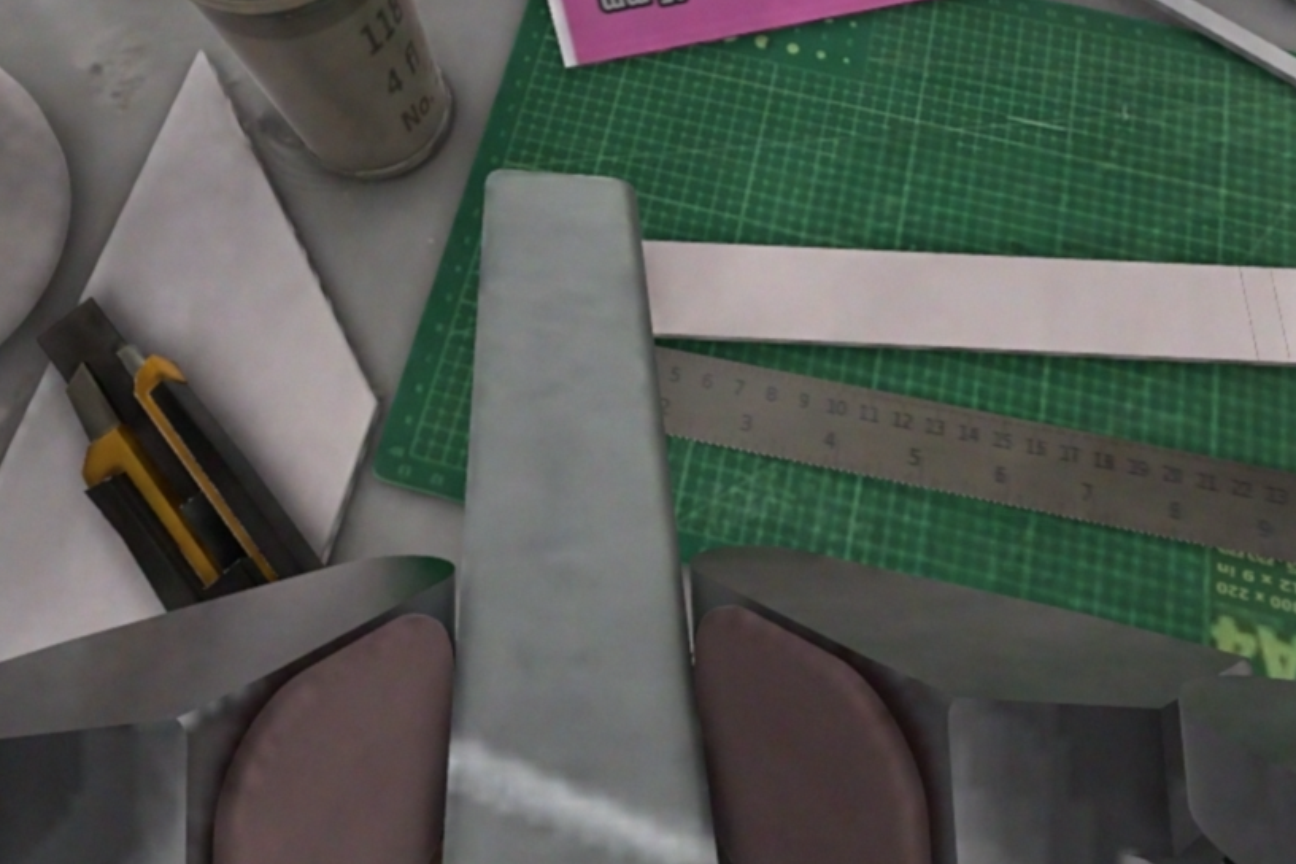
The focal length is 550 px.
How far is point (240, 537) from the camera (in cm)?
14.9
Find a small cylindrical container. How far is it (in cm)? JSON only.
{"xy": [385, 110], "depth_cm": 16.3}
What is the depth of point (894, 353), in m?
0.17
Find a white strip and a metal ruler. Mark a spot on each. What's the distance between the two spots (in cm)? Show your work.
White strip: at (1137, 313), depth ≈ 17.1 cm
Metal ruler: at (763, 402), depth ≈ 17.0 cm
Gap in the image plane ≈ 12.0 cm
Depth gap = 17.1 - 17.0 = 0.1 cm
Distance = sqrt(gap in the image plane^2 + depth gap^2) = sqrt(12.0^2 + 0.1^2) = 12.0 cm
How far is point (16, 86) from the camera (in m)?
0.18
